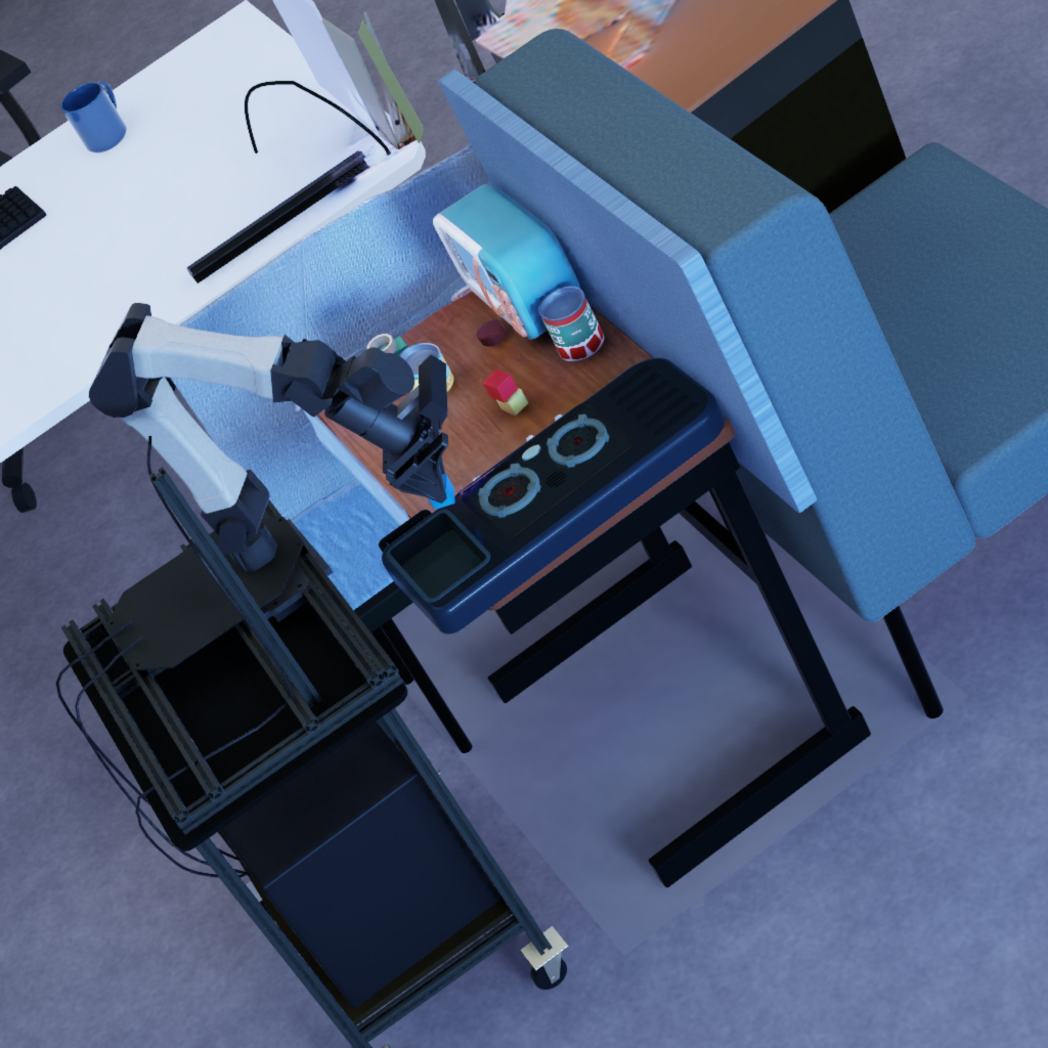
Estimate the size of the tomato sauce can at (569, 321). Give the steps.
Physical span ~ 10.5 cm
Opposite edges: (554, 289), (587, 358)
Span in pixels = sqrt((587 - 554)**2 + (358 - 289)**2) = 76 px
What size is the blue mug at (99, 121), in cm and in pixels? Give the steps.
Physical span ~ 11.9 cm
Opposite edges: (78, 87), (115, 145)
Span in pixels = sqrt((115 - 78)**2 + (145 - 87)**2) = 69 px
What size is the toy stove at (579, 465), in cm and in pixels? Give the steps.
Physical span ~ 47.5 cm
Opposite edges: (406, 595), (695, 379)
Span in pixels = sqrt((695 - 406)**2 + (595 - 379)**2) = 361 px
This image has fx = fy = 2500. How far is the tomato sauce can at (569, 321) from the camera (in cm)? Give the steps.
Distance from the camera = focal length * physical span / span in pixels = 2500 * 10.5 / 76 = 345.4 cm
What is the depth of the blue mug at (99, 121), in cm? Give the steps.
Distance from the camera = focal length * physical span / span in pixels = 2500 * 11.9 / 69 = 431.2 cm
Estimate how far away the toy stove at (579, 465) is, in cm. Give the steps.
Distance from the camera = focal length * physical span / span in pixels = 2500 * 47.5 / 361 = 328.9 cm
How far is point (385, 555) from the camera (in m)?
3.285
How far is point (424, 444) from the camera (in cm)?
316.9
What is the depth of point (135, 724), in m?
3.317
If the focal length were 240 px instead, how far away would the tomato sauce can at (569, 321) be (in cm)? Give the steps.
Distance from the camera = focal length * physical span / span in pixels = 240 * 10.5 / 76 = 33.2 cm
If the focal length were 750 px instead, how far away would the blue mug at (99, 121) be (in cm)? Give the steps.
Distance from the camera = focal length * physical span / span in pixels = 750 * 11.9 / 69 = 129.3 cm
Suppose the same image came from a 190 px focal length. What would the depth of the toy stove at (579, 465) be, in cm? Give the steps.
Distance from the camera = focal length * physical span / span in pixels = 190 * 47.5 / 361 = 25.0 cm
